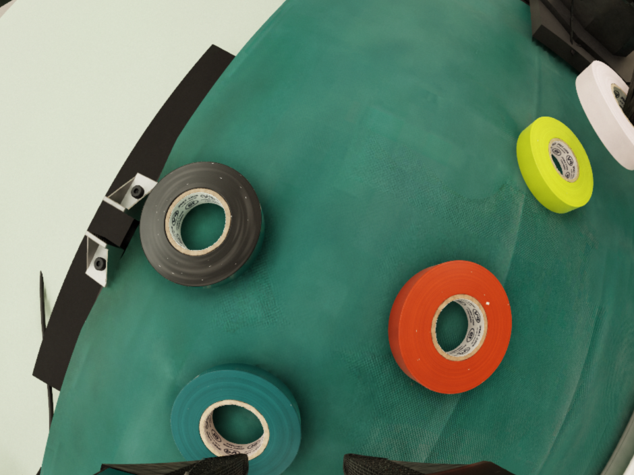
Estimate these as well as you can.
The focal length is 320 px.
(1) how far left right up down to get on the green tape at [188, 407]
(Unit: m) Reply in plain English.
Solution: Lining up the fingers on the green tape at [188, 407] means moving them 0.056 meters left and 0.015 meters up.
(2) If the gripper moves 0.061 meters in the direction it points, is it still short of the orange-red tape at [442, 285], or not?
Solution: No.
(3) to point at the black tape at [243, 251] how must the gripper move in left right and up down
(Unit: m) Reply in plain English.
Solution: To center the black tape at [243, 251] on the tool axis, the gripper moves 0.027 meters left and 0.098 meters up.
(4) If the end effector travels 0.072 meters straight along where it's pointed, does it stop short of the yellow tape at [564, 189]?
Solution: No.
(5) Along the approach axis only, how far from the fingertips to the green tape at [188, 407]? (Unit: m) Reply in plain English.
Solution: Only counting the approach direction, the green tape at [188, 407] is forward of the fingertip plane by 0.026 meters.
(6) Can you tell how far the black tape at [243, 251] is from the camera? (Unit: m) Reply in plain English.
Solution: The black tape at [243, 251] has a depth from the camera of 0.159 meters.
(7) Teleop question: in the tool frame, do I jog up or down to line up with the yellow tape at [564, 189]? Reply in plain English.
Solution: In the end effector's frame, pointing straight at the yellow tape at [564, 189] requires the gripper to move up.
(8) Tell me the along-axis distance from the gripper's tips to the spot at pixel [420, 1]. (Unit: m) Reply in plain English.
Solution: The spot at pixel [420, 1] lies ahead of the gripper tips, along the gripper axis, by 0.059 meters.
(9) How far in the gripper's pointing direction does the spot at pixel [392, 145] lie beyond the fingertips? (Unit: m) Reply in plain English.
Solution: The approach depth from the fingertips to the spot at pixel [392, 145] is about 0.052 meters.
